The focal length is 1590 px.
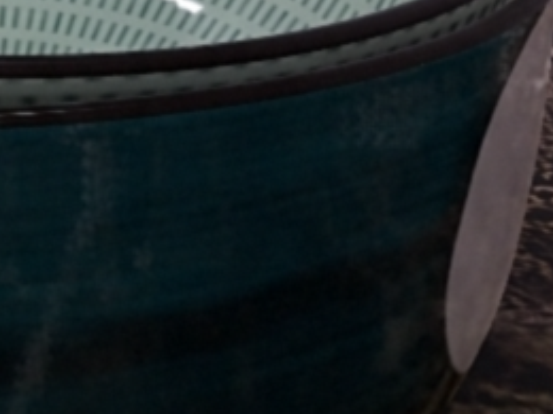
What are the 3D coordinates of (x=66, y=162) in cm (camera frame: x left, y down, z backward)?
(1.4, -0.3, -11.0)

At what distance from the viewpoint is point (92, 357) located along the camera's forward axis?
117mm

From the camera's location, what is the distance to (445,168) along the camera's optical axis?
0.129 meters

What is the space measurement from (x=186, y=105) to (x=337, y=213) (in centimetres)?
1.7

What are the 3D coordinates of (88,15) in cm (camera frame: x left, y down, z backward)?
(2.4, -2.4, -20.3)

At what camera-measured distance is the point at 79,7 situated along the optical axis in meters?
0.203

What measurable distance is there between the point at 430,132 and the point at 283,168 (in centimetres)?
1.5

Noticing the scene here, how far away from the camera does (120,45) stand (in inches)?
7.87

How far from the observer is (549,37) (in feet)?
0.478

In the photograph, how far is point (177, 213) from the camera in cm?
11.4

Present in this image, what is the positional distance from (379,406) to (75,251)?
0.116 ft

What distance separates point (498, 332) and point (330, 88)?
0.106 meters

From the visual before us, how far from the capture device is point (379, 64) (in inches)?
4.70

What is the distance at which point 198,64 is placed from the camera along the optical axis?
0.369 ft

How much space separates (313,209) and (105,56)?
0.066 ft

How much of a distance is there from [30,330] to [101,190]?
0.012 m

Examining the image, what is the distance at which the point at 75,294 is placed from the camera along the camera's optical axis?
0.114 m

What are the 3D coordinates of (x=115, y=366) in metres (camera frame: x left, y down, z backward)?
(0.012, 0.012, -0.118)
